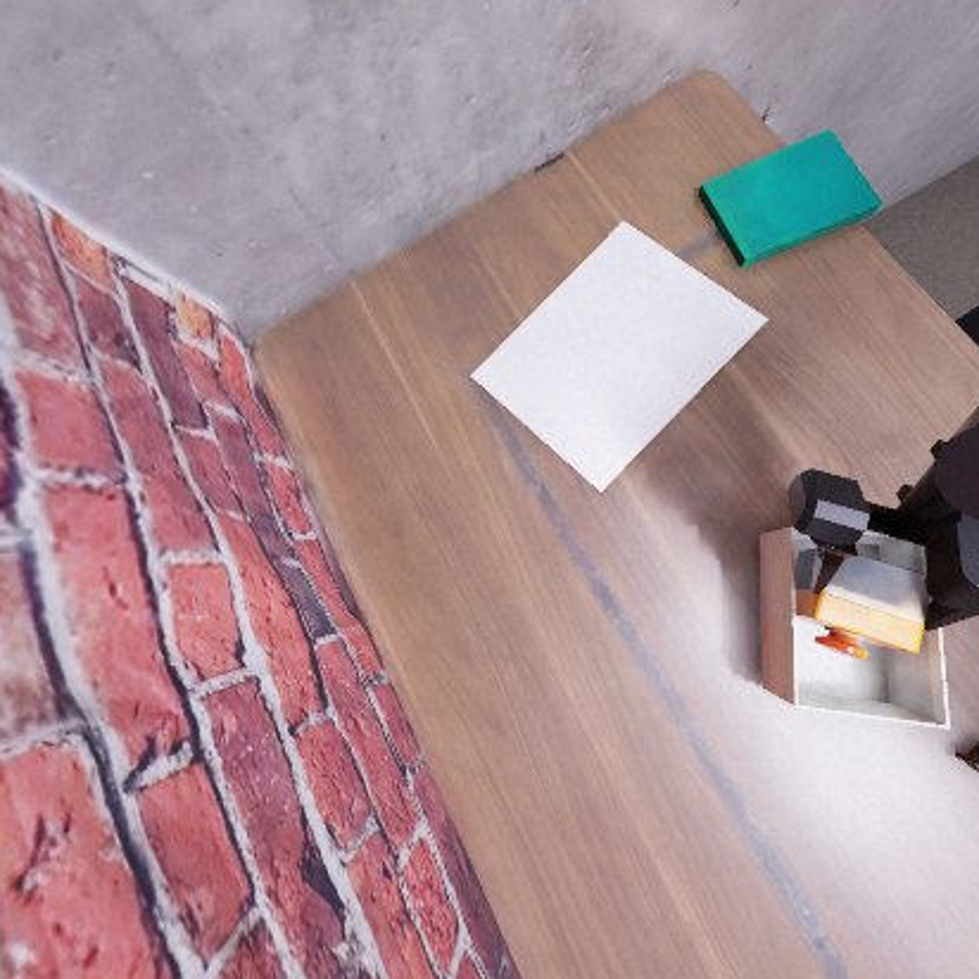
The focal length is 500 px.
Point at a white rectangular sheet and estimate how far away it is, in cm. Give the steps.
Position in the image: (645, 302)
Edges: (535, 434), (695, 269)
Size in the image = sqrt((695 - 535)**2 + (434 - 269)**2) = 230 px
Real size ~ 28.1 cm
Depth = focal length * real size / size in the image = 500 * 28.1 / 230 = 61.1 cm
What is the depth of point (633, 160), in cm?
65.7
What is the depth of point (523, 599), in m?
0.564
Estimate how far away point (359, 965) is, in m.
0.329
